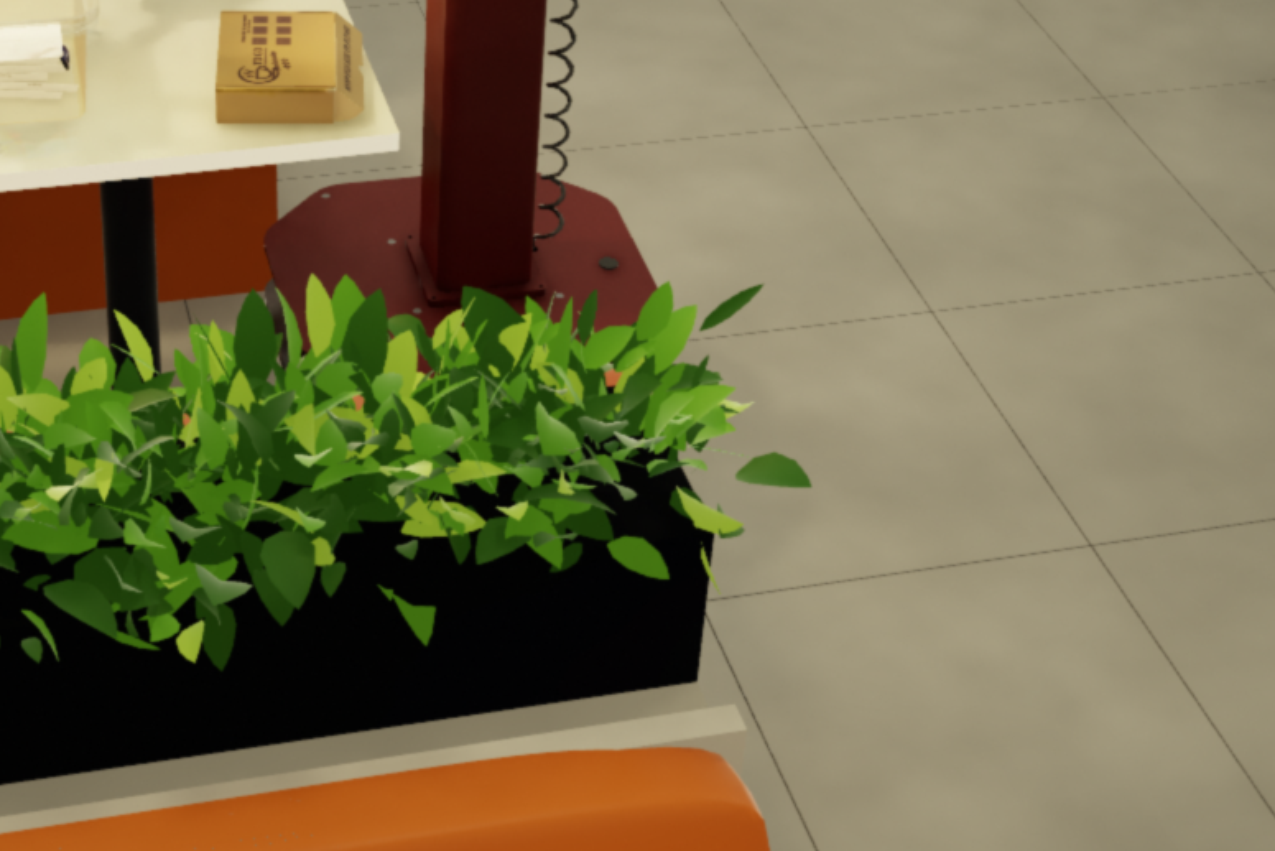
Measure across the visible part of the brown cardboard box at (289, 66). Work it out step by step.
Physical size ~ 18.1 cm
Opposite edges: (217, 66), (358, 66)
Apparent size = 358 - 217 = 141 px
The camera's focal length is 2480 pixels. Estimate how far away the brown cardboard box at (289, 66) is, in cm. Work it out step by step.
Depth = focal length * physical size / apparent size = 2480 * 18.1 / 141 = 318.4 cm
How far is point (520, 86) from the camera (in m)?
3.341
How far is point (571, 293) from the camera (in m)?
3.533
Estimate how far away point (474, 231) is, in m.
3.456
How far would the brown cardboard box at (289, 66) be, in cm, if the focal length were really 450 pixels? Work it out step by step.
Depth = focal length * physical size / apparent size = 450 * 18.1 / 141 = 57.8 cm
